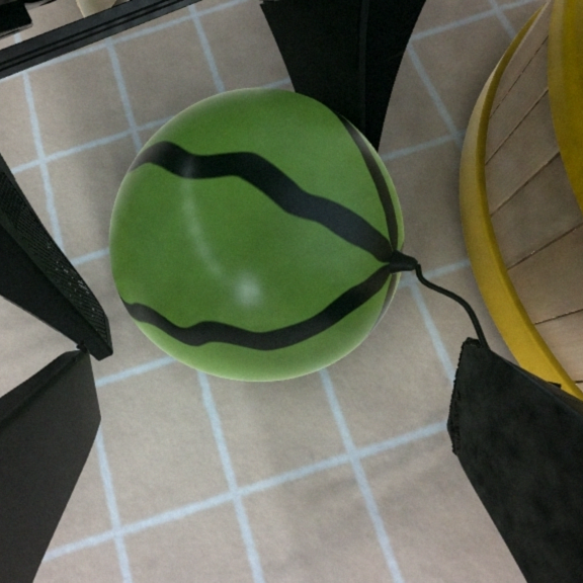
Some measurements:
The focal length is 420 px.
**Question:** what sideways move puts the gripper in line with the spot at pixel 556,141 (mm)? Count left as positive.
**Answer:** -67

**Question:** wrist view, how much up or down to line the jaws with the spot at pixel 214,393 (mm)? Count up as positive.
**Answer:** -32

**Question:** Is the spot at pixel 214,393 beyond where the jaws end up after a 20 mm advance along their pointing direction? (Y/N)
**Answer:** Y

**Question:** Should you shift left or right to be lined up with the spot at pixel 214,393?
**Answer:** left

**Question:** how far till the fingertips are even with the spot at pixel 556,141
In mm, please.
**Answer:** 30

